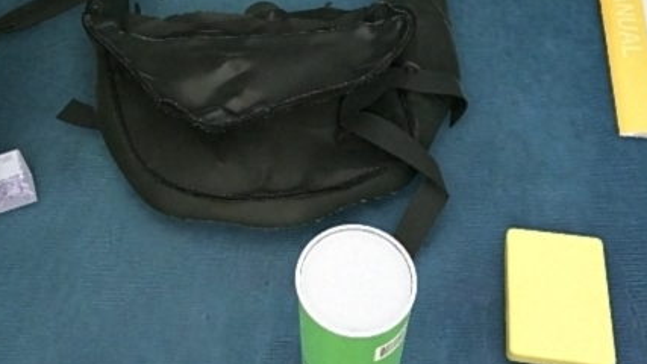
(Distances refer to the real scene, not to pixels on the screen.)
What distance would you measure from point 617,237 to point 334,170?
0.238 m

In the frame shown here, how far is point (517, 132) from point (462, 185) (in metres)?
0.077

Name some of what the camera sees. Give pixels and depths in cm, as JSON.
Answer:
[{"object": "yellow sponge", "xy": [540, 287], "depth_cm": 68.9}, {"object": "black backpack", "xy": [279, 158], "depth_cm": 74.3}]

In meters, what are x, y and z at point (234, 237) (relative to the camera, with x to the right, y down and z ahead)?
(-0.078, 0.047, 0.738)

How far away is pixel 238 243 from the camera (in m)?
0.735

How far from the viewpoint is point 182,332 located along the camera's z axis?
69.4 cm

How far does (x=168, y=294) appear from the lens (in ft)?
2.330

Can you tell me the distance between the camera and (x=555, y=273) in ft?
2.280

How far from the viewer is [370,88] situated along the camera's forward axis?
2.548 ft

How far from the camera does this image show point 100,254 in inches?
28.67

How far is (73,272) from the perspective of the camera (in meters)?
0.719

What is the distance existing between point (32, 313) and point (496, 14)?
1.727ft

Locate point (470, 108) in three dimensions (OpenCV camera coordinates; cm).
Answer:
(13.4, -6.9, 80.7)

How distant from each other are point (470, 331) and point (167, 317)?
24.1 centimetres

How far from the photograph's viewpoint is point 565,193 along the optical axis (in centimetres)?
76.2
